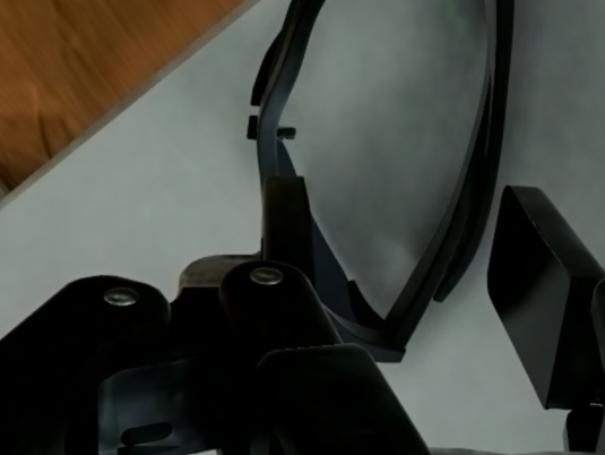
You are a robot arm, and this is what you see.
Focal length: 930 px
What's the extra depth of point (7, 17) beyond the black sunglasses at pixel (452, 251)? In inches, please.
Answer: 34.7 inches
Which of point (270, 389) or point (579, 437) is the shorter distance from the camera?
Answer: point (270, 389)
How much is the distance from point (579, 437) to point (138, 292)? In inches, please.
Answer: 2.5 inches
Estimate the camera's range to point (381, 291). In inches, please.
Answer: 10.8 inches
Which of these is closer to the viewer: point (560, 59) or point (139, 297)?
Answer: point (139, 297)
